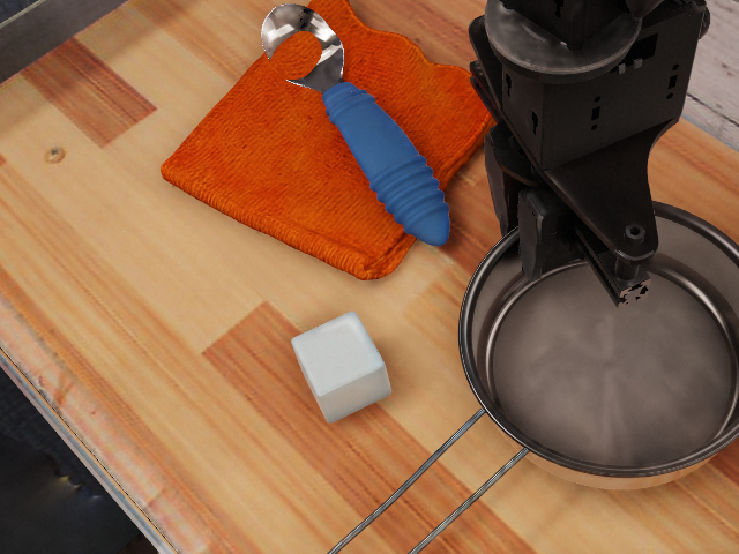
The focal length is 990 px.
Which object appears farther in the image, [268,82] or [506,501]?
[268,82]

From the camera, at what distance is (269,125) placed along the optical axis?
40.5 centimetres

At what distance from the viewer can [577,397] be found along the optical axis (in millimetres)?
326

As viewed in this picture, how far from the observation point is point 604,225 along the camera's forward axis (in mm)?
268

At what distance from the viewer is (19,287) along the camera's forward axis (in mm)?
387

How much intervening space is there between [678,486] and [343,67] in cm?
21.6

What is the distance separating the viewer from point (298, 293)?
36.9cm

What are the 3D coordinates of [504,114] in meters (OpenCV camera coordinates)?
(0.040, -0.049, 0.294)

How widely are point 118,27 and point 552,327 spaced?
253 millimetres

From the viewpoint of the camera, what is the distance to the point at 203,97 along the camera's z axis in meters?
0.429

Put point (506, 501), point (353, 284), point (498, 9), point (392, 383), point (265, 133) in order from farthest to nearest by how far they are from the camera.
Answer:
point (265, 133)
point (353, 284)
point (392, 383)
point (506, 501)
point (498, 9)

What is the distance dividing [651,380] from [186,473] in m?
0.160

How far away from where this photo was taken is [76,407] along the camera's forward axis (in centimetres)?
35.5

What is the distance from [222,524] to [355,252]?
0.107 m

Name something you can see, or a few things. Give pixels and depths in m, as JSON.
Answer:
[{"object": "light grey cube", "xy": [340, 350], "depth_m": 0.328}, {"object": "spoon", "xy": [375, 130], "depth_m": 0.379}, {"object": "silver metal pan", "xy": [595, 369], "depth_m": 0.330}]

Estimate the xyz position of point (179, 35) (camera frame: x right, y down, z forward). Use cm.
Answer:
(-8.6, -11.0, 45.1)

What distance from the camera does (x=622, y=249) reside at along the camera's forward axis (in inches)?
10.38

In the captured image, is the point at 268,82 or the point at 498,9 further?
the point at 268,82
